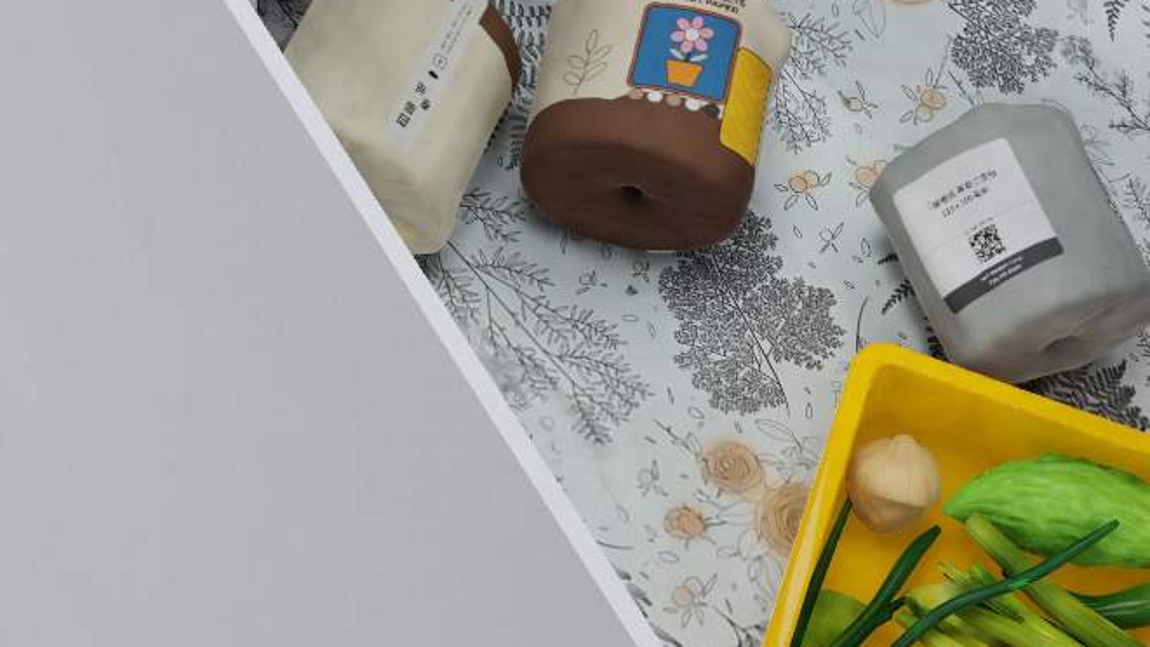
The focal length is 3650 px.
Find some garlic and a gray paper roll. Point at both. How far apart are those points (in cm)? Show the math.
Garlic: pixel (893, 493), depth ≈ 177.3 cm
Gray paper roll: pixel (999, 213), depth ≈ 178.7 cm
Difference across the image ≈ 14.6 cm
Depth difference = 178.7 - 177.3 = 1.4 cm
Total distance = √(difference across the image² + depth difference²) = √(14.6² + 1.4²) = 14.7 cm
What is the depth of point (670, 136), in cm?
178.7
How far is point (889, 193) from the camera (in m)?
1.823
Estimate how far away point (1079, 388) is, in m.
1.852
